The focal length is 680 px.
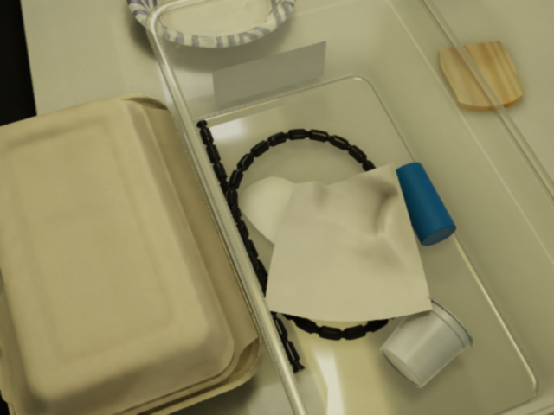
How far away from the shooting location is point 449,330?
0.444 m

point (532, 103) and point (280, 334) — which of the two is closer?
point (280, 334)

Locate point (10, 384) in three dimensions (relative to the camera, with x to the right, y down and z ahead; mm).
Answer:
(-160, 107, 409)

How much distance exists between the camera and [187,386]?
0.415 meters

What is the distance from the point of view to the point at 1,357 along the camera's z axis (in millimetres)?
421

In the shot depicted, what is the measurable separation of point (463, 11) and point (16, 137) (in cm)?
42.1

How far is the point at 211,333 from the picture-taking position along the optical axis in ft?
1.349

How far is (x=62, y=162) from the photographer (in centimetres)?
45.6

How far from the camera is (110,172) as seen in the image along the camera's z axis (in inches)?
17.89

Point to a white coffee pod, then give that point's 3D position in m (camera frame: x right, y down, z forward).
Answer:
(415,337), at (0.091, 0.085, 0.445)

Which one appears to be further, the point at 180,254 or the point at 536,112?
the point at 536,112

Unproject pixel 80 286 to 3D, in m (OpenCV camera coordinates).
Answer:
(-0.121, 0.049, 0.417)

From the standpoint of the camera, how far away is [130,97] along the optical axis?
52.4 centimetres

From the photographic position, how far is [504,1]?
0.652m

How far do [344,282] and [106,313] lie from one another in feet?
0.558

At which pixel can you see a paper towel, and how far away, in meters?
(320, 257), 0.500 meters

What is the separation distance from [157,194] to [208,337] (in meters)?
0.103

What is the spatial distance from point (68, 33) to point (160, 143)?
0.184 m

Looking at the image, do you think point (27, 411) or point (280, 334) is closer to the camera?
point (27, 411)
